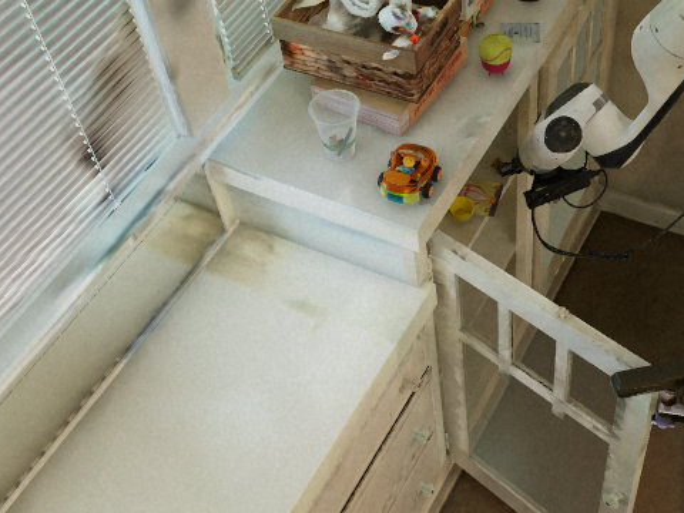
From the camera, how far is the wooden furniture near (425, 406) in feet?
7

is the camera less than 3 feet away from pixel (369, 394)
No.

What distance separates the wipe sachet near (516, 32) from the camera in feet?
6

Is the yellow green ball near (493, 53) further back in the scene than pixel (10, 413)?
Yes.

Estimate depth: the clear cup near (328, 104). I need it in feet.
6

